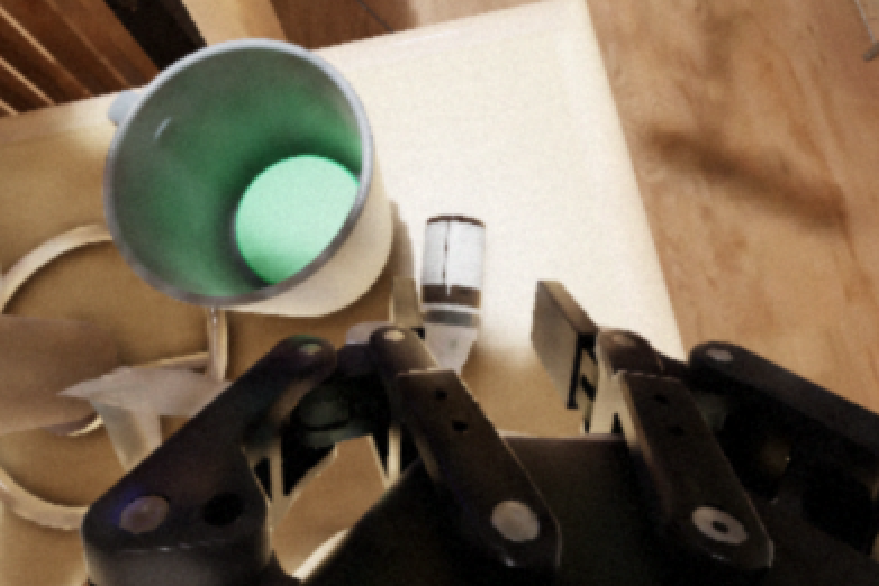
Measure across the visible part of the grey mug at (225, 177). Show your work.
True size ≈ 9.0 cm
Opposite edges: (103, 177), (382, 177)
Apparent size = 382 - 103 = 279 px
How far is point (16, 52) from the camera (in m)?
0.370
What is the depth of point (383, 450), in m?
0.116
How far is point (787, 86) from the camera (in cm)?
100.4
